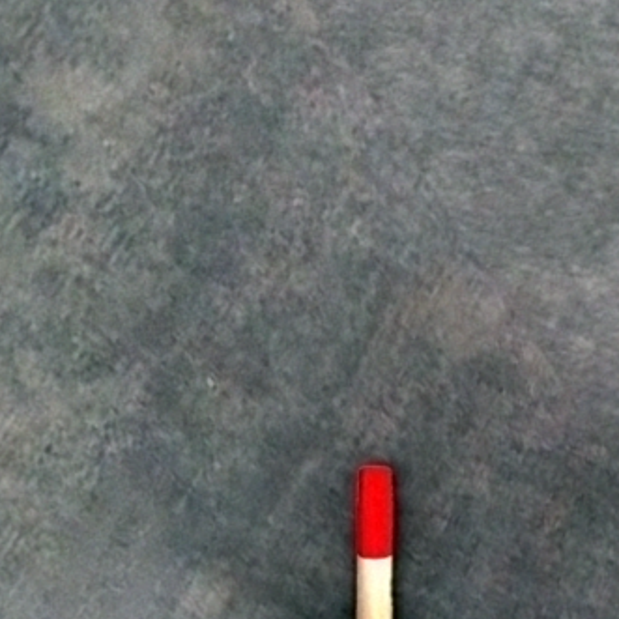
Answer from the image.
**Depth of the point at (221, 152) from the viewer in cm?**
23.8 cm

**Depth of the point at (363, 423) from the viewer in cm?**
18.4 cm

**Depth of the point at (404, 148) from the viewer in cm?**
22.4 cm

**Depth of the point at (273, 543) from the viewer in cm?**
17.4 cm

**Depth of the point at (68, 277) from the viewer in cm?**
22.8 cm

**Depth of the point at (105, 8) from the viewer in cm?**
27.3 cm

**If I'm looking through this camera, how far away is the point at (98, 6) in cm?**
27.3 cm

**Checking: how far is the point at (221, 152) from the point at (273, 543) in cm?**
19.9 cm

